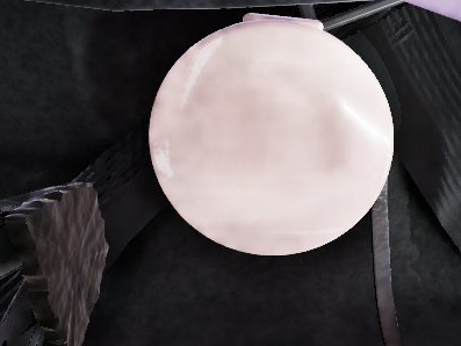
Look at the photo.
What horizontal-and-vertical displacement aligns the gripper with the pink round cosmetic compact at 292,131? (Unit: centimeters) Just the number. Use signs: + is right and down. 0.0, -0.8
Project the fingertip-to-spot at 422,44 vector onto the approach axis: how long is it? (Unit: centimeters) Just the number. 4.0
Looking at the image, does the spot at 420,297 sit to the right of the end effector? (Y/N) Y
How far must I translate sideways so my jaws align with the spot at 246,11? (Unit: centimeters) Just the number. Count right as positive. -1.2
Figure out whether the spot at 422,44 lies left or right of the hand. right
